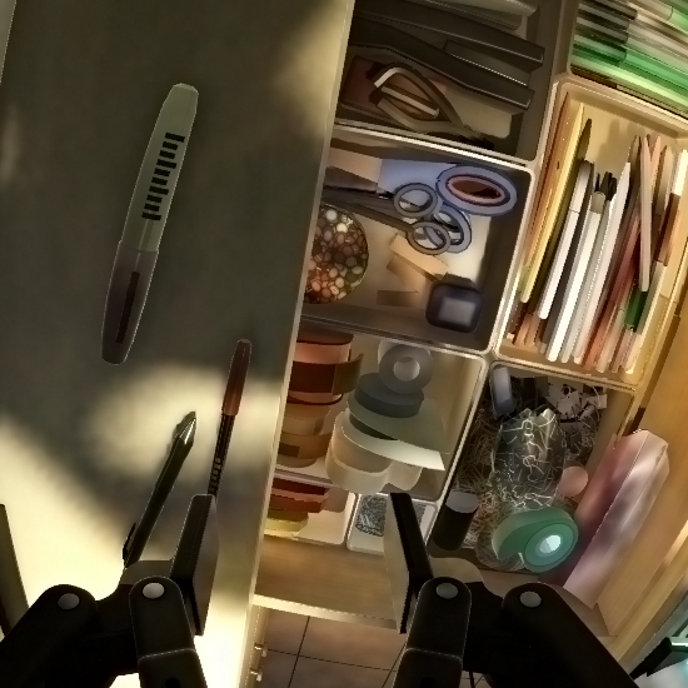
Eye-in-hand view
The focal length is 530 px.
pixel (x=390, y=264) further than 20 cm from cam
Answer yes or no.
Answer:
Yes
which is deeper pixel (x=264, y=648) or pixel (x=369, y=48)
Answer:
pixel (x=264, y=648)
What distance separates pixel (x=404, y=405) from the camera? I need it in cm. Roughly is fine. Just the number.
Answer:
43
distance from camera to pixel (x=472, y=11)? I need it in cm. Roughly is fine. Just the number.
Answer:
35
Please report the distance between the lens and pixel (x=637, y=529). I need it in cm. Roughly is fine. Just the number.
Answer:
43
